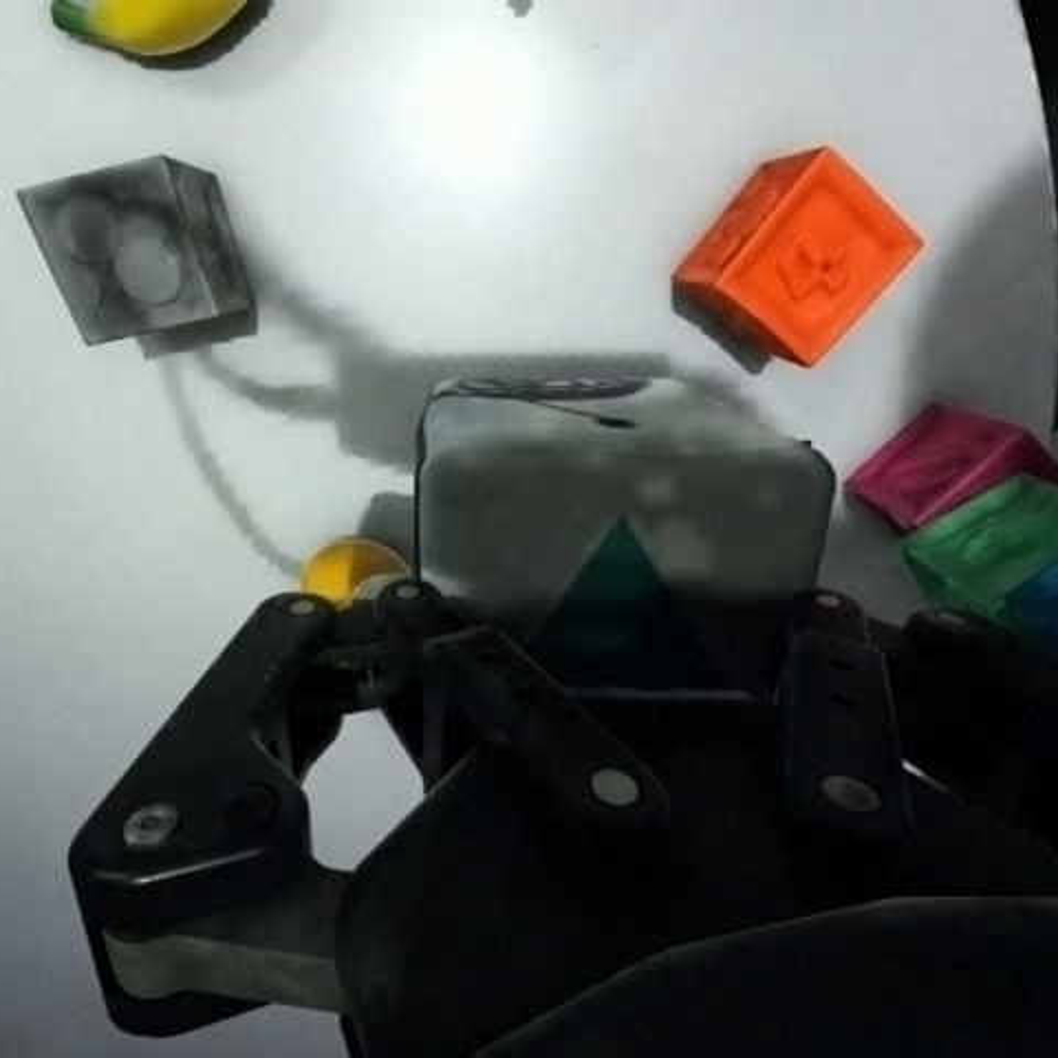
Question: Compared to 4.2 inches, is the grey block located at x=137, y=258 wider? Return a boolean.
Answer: False

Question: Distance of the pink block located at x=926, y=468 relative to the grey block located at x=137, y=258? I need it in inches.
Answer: roughly 13.4 inches

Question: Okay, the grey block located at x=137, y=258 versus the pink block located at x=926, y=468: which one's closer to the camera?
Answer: The closer one is the grey block.

